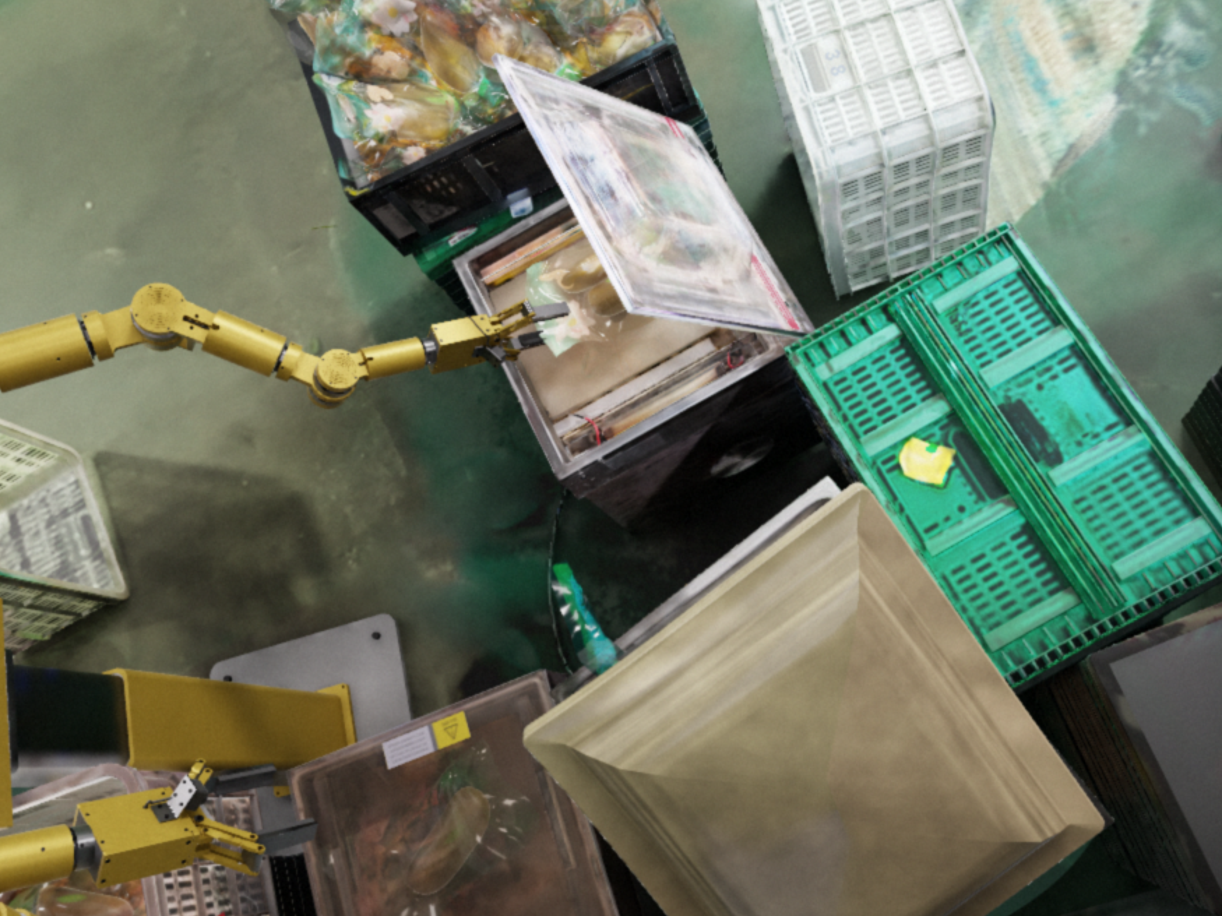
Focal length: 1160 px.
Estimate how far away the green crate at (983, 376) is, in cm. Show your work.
Real size ≈ 59.8 cm
Edge pixels: (891, 286), (1133, 621)
Size in the image = sqrt((1133 - 891)^2 + (621 - 286)^2) = 413 px
Distance = focal length * real size / size in the image = 1160 * 59.8 / 413 = 168.0 cm
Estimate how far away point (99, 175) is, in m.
3.078
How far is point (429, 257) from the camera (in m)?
2.106
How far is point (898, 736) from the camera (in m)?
1.223
